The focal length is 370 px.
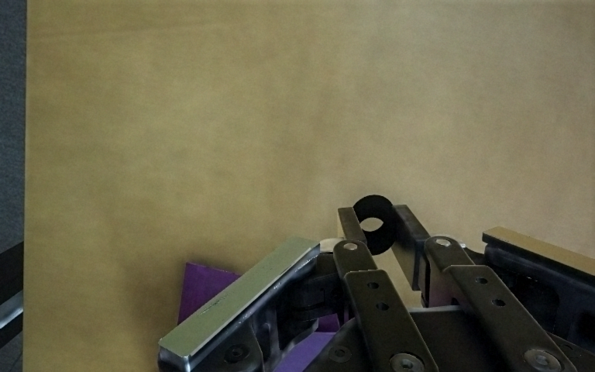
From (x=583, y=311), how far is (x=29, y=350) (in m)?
0.318

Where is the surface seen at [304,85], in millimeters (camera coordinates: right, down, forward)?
(3, -53, 193)

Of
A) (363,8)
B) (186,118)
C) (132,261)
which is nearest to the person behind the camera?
(363,8)

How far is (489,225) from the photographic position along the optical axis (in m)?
0.210

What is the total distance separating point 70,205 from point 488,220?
24.7 centimetres

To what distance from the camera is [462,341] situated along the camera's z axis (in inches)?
3.30

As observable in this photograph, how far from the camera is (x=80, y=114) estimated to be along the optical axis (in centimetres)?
20.4

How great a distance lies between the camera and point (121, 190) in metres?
0.216

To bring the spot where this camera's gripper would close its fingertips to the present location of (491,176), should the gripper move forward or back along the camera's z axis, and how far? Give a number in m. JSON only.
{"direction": "forward", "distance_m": 0.030}

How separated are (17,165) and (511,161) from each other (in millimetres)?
1201

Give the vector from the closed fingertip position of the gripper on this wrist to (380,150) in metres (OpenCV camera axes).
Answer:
(0.011, -0.038, 0.029)

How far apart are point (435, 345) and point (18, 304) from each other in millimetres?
336

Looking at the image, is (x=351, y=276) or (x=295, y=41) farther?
(x=295, y=41)

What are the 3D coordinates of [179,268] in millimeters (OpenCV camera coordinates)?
(-74, 52, 230)

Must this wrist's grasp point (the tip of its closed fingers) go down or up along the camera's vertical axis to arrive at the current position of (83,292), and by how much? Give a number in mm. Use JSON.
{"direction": "down", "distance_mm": 51}

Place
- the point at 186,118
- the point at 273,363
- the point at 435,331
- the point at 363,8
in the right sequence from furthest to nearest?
the point at 186,118, the point at 363,8, the point at 273,363, the point at 435,331

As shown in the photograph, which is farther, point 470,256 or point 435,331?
point 470,256

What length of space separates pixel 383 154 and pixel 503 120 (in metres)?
0.064

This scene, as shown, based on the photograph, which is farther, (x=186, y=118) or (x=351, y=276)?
(x=186, y=118)

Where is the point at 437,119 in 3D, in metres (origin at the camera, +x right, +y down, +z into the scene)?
(0.074, -0.035, 0.194)

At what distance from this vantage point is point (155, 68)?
195 mm

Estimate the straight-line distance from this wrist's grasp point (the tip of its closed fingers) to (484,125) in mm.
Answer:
85

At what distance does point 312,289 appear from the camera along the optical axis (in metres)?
0.118

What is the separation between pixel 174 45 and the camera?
0.191 meters

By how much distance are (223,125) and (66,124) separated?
9.0 cm

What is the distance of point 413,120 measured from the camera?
19.5cm

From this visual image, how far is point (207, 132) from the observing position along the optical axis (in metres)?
0.203
